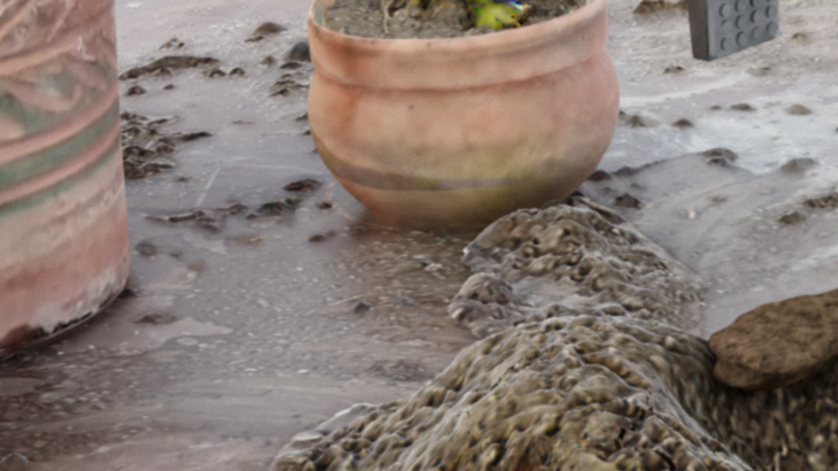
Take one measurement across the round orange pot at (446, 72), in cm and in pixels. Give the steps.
Actual size ≈ 8.8 cm
Edge pixels: (310, 82), (605, 42)
Apparent size = √((605 - 310)² + (82 - 42)²) = 298 px
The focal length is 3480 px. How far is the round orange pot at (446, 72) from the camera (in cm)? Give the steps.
Depth = focal length × actual size / apparent size = 3480 × 8.8 / 298 = 102.8 cm
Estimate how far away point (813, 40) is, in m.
1.191
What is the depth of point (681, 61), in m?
1.177
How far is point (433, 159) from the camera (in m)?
0.994
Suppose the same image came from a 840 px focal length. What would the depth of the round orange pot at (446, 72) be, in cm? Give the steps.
Depth = focal length × actual size / apparent size = 840 × 8.8 / 298 = 24.8 cm
